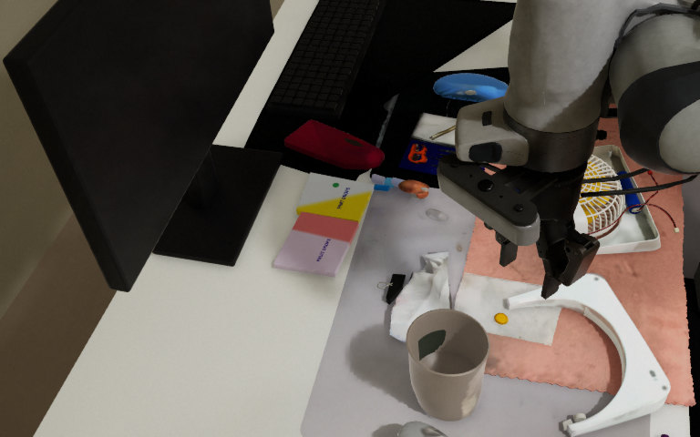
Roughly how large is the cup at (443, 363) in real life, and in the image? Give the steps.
Real size ≈ 13.2 cm
Edge pixels: (433, 416), (454, 309)
Size in the image = √((454 − 433)² + (416 − 309)²) = 109 px
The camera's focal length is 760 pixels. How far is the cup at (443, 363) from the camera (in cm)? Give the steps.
Distance = focal length × real size ÷ size in the image = 760 × 13.2 ÷ 109 = 92.0 cm
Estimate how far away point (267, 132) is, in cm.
129.4
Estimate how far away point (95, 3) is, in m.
0.754
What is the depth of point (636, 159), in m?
0.608
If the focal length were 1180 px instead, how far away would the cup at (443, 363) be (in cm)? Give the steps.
Distance = focal length × real size ÷ size in the image = 1180 × 13.2 ÷ 109 = 142.9 cm
